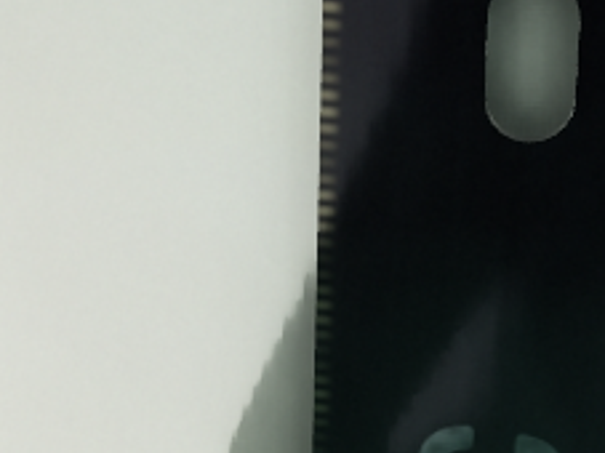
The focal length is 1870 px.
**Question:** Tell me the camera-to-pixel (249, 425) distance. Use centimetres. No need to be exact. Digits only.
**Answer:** 12

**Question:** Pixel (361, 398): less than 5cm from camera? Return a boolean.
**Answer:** false

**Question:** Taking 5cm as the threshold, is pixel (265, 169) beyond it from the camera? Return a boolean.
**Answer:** true

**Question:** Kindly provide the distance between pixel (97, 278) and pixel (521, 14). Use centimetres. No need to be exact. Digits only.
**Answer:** 3

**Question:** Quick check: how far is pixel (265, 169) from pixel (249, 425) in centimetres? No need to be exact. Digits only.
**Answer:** 2

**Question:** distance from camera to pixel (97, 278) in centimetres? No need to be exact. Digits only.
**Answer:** 12

